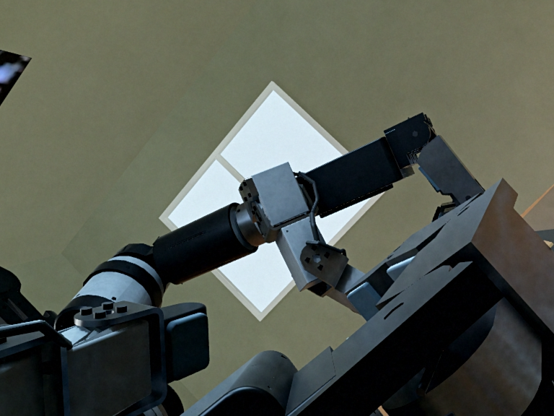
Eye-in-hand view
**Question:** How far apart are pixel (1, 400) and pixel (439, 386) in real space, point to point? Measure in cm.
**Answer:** The distance is about 11.1 centimeters.

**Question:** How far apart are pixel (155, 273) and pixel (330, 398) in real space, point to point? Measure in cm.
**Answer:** The distance is about 43.1 centimeters.

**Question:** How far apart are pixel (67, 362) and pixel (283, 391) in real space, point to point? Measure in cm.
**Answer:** The distance is about 9.7 centimeters.

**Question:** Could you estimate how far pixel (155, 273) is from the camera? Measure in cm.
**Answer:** Maybe 47.0 centimeters.

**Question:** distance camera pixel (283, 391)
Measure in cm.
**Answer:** Around 7.1 centimeters.

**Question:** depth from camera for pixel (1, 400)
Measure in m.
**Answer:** Close to 0.123 meters.

